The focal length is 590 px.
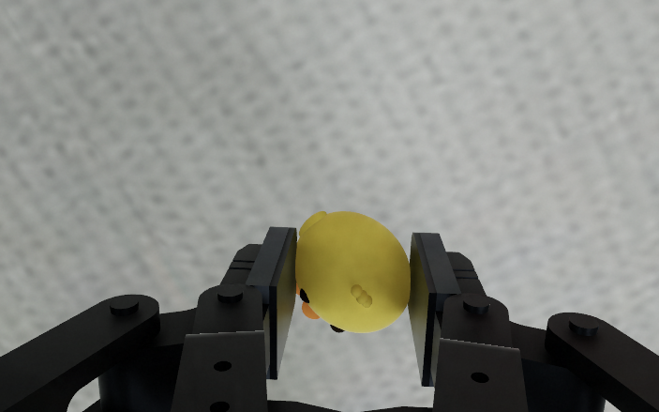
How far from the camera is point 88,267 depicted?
264 mm

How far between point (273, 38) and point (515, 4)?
9.3cm

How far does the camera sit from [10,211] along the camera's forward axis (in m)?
0.257

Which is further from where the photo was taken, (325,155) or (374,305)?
(325,155)

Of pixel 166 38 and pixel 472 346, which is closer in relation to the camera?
pixel 472 346

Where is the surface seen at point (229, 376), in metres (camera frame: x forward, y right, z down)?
(0.082, -0.014, 0.023)

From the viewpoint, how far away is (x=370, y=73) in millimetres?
230

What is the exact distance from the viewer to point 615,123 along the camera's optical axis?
0.759 ft

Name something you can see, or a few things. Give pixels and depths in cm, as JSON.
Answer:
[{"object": "yellow duck", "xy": [363, 291], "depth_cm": 14.3}]

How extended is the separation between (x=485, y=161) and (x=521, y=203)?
2.4 cm

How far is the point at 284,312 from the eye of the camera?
137 mm

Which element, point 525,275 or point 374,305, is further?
point 525,275

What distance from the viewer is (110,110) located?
241 millimetres

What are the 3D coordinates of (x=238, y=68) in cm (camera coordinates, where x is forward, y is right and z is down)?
(23.2, -3.6, -5.4)

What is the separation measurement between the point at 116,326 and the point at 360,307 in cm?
6.1

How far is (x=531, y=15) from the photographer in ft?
0.722

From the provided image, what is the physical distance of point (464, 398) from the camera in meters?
0.079

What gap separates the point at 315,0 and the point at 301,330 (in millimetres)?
142
